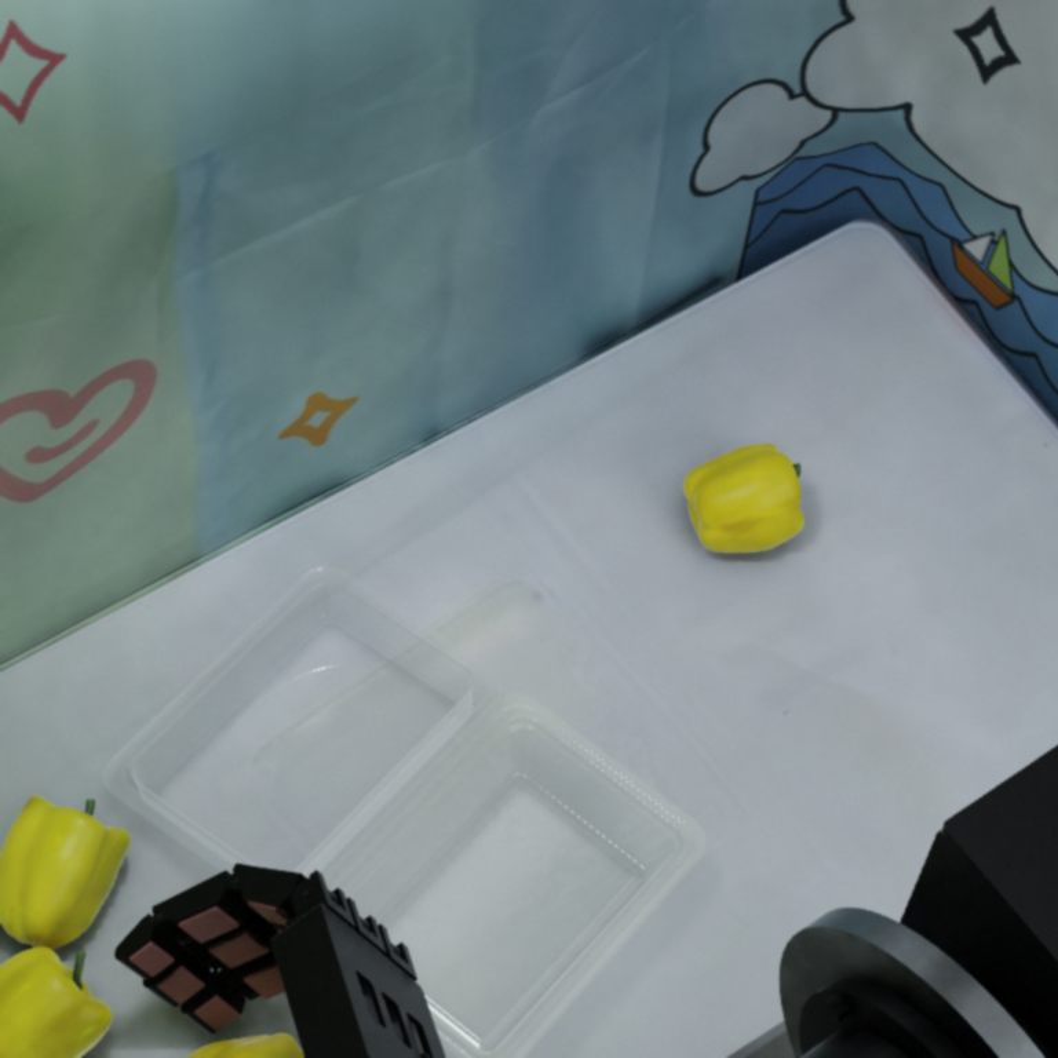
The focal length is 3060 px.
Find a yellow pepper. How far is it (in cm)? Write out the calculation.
Pixel: (39, 879)
Edges: (19, 942), (90, 799)
Apparent size = √((90 − 19)² + (942 − 799)²) = 160 px
True size ≈ 10.1 cm
Depth = focal length × true size ÷ apparent size = 3060 × 10.1 ÷ 160 = 193.2 cm
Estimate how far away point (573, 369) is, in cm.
225.7
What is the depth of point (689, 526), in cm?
219.8
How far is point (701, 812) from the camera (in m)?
2.08
